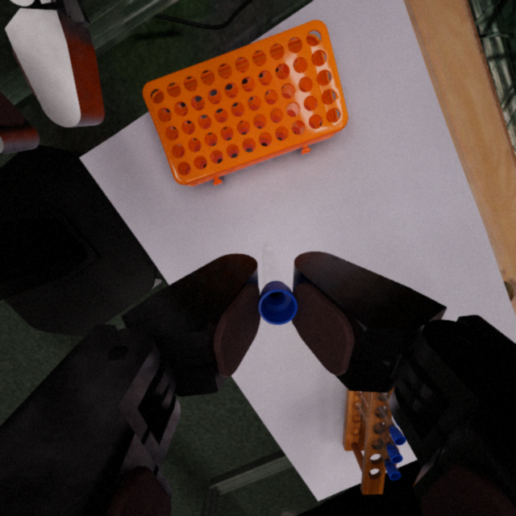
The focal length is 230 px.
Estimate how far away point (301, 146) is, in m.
0.32
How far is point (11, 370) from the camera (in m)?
1.07
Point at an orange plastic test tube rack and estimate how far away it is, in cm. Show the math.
Location: (293, 107)
Edges: (161, 142), (338, 75)
Span in the image = √((338 − 161)² + (142 − 75)²) = 189 px
Physical span ≈ 23.4 cm
Distance from the camera = focal length × physical span / span in the image = 230 × 23.4 / 189 = 28.5 cm
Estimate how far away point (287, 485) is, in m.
1.25
